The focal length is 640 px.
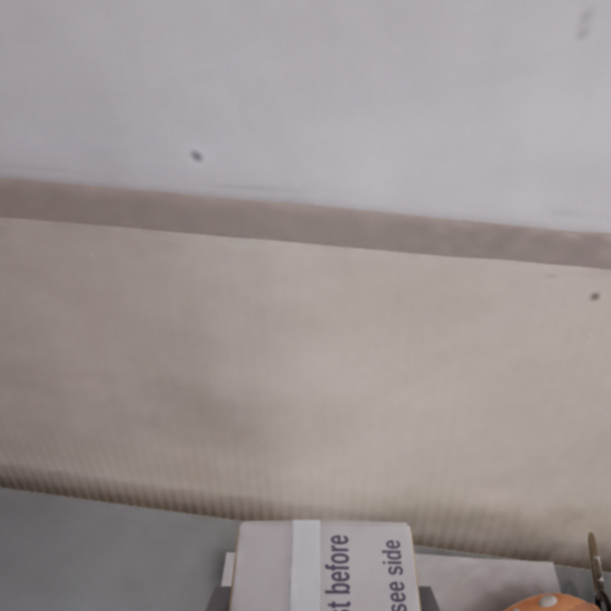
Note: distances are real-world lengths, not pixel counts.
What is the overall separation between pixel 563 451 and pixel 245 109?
21.8 cm

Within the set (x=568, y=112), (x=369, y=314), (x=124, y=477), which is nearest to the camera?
(x=568, y=112)

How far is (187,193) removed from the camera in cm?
26.9

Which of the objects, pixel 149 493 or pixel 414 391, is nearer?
pixel 414 391

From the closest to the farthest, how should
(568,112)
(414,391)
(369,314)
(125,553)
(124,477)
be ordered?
(568,112) → (369,314) → (414,391) → (125,553) → (124,477)

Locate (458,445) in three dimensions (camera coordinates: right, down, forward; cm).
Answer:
(7.6, 7.0, 32.1)

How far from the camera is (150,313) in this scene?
0.298m

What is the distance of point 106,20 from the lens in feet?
0.752

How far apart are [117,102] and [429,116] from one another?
0.389ft

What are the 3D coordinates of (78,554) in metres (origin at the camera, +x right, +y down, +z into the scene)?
(-0.121, 0.133, 0.349)

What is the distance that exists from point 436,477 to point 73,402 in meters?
0.198

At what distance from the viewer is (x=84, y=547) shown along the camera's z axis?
1.154ft

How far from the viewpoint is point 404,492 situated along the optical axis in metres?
0.352

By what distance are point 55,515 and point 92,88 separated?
0.793 feet

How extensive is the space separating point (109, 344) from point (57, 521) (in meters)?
0.121

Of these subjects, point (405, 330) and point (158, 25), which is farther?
point (405, 330)

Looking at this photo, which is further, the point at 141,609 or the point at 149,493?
the point at 149,493

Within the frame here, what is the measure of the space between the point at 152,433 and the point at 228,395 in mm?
60

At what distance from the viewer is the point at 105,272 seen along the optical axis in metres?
0.287

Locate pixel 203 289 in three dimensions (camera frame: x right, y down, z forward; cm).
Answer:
(-4.5, -0.7, 28.4)

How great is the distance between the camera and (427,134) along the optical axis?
23.6 cm

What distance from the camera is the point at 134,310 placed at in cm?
29.9

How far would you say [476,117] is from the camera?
228mm
